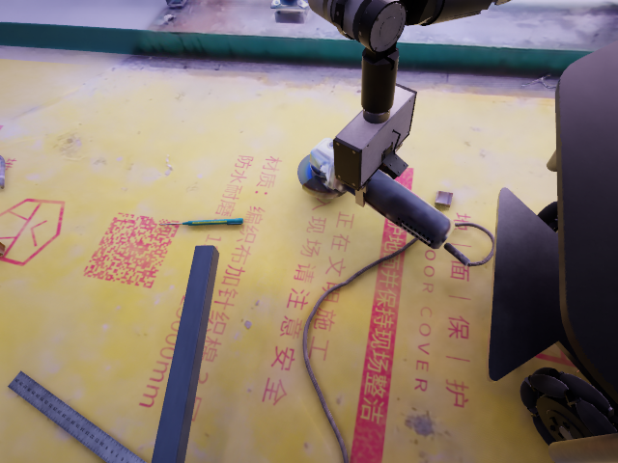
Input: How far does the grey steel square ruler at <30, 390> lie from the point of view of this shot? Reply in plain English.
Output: Roughly 0.61 m.
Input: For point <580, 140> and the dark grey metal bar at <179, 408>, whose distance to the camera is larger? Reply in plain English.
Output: Farther: the dark grey metal bar at <179, 408>
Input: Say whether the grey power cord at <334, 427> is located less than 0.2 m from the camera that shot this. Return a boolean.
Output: False
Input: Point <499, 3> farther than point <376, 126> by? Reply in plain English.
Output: About 0.10 m.
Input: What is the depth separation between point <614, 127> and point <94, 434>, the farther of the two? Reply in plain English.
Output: Something like 0.20 m.
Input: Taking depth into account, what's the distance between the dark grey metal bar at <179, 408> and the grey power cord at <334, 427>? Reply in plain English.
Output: 0.21 m
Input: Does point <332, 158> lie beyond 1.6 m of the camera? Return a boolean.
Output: False
